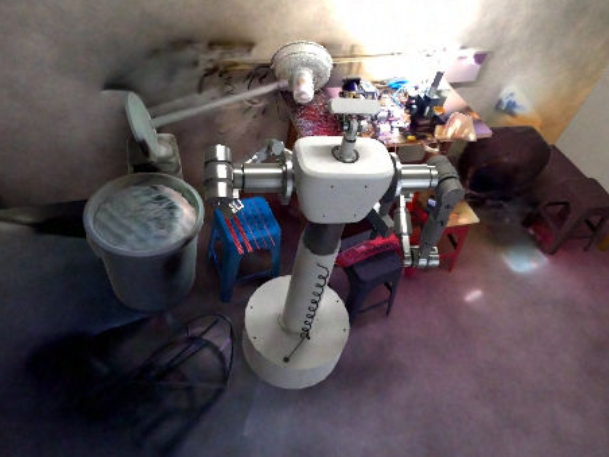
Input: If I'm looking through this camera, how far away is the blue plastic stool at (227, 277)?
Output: That's 241 centimeters.
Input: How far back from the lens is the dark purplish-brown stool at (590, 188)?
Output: The dark purplish-brown stool at (590, 188) sits about 305 centimeters away.
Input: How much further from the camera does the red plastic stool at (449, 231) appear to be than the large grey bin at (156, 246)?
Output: About 50 centimeters.
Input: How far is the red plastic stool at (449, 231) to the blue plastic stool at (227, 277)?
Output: About 127 centimeters apart.
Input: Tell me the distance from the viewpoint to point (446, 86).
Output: It's 247 centimeters away.
